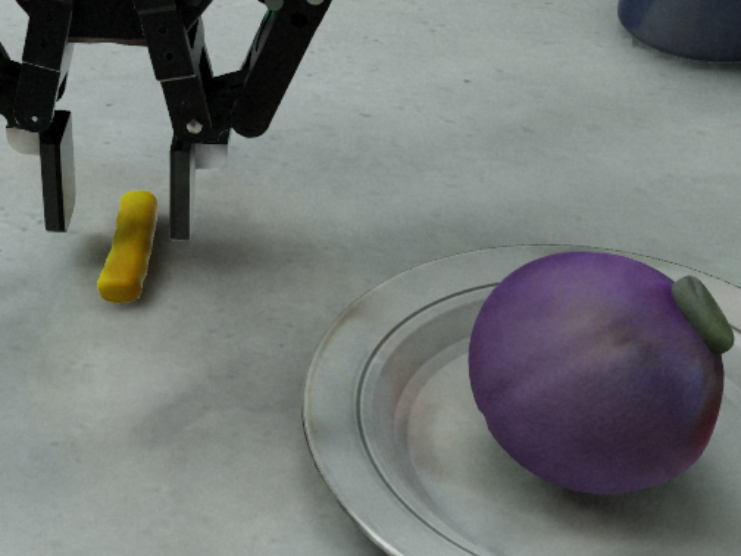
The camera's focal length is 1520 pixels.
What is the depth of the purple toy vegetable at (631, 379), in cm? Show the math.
Physical size: about 6.5 cm
Edges: (469, 345), (721, 399)
Size in pixels = sqrt((721 - 469)^2 + (399 - 345)^2) = 258 px
Distance from the camera = focal length * physical size / size in pixels = 1520 * 6.5 / 258 = 38.3 cm
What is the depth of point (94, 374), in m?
0.464
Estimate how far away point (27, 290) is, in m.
0.500
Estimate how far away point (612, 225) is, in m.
0.524
